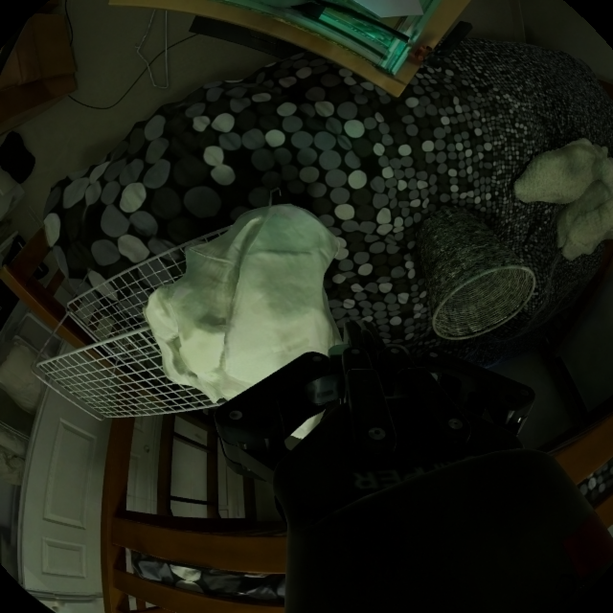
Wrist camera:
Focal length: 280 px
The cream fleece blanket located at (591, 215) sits 20.8 inches from the camera.
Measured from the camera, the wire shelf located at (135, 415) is 20.8 inches away.
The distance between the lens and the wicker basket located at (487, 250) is 19.0 inches.
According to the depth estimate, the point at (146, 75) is 30.2 inches from the camera.
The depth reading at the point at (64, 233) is 22.2 inches.
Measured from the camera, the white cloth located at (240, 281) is 10.9 inches away.
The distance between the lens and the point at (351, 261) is 29.1 inches.
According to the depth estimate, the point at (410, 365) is 4.4 inches from the camera.
